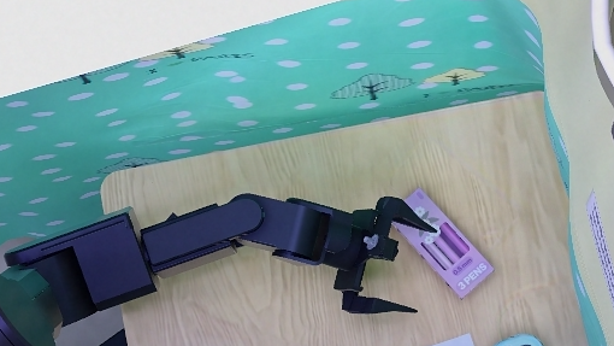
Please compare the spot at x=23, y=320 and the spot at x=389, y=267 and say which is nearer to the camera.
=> spot at x=23, y=320
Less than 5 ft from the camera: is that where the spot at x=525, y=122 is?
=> no
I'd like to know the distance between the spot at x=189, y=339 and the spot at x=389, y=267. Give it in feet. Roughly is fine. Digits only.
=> 1
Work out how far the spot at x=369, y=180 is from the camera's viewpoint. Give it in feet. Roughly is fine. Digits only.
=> 11
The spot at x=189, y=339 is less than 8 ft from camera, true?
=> no
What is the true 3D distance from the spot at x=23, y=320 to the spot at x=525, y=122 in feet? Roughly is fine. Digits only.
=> 3
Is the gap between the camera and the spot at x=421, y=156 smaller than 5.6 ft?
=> no
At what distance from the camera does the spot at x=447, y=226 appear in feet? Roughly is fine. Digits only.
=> 11
